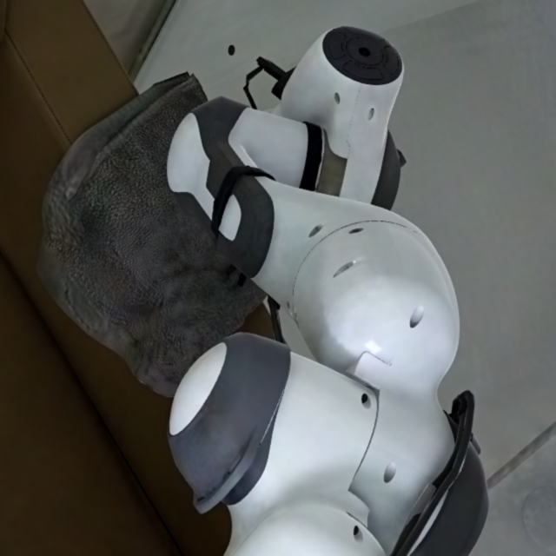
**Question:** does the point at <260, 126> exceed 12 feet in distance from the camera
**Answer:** no

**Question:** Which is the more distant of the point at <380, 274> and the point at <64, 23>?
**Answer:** point at <64, 23>

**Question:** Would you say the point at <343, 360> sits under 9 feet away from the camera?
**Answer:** yes

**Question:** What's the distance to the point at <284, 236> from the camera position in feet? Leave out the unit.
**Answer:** 4.7

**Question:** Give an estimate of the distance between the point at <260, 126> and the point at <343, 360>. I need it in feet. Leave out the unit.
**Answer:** 1.1

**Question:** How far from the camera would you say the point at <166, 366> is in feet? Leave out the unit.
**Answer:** 6.2

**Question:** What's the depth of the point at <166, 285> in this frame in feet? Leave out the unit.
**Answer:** 6.3

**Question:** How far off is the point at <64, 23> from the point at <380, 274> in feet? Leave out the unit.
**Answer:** 2.7

